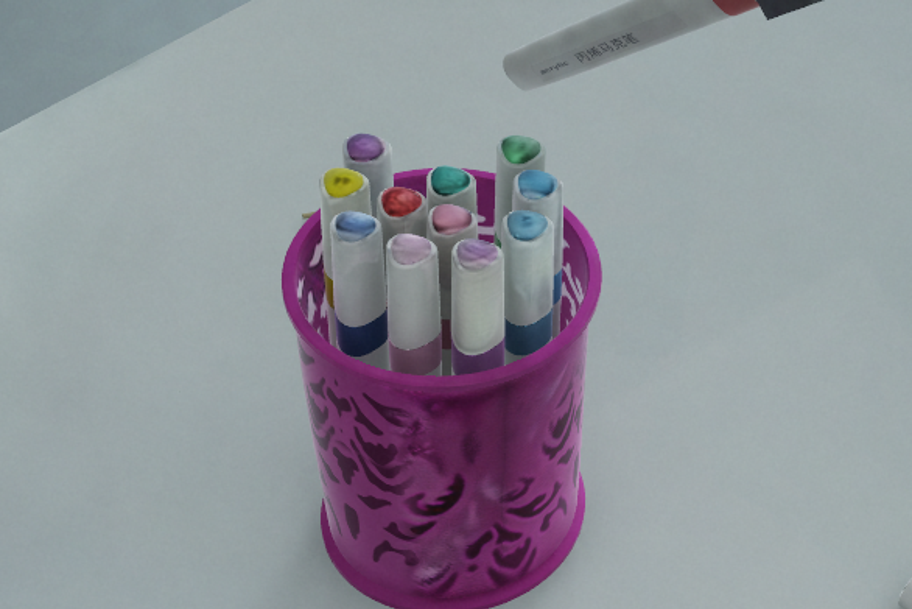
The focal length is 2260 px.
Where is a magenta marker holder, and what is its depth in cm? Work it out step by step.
Location: (455, 489)
Edges: (308, 412), (583, 409)
Size in pixels = √((583 - 308)² + (412 - 409)²) = 275 px
Real size ≈ 7.6 cm
Distance from the camera = focal length · real size / size in pixels = 2260 · 7.6 / 275 = 62.5 cm
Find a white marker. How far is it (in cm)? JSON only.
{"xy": [564, 52], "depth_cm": 59.6}
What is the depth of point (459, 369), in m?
0.59
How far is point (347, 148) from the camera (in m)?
0.59
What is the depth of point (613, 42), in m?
0.58
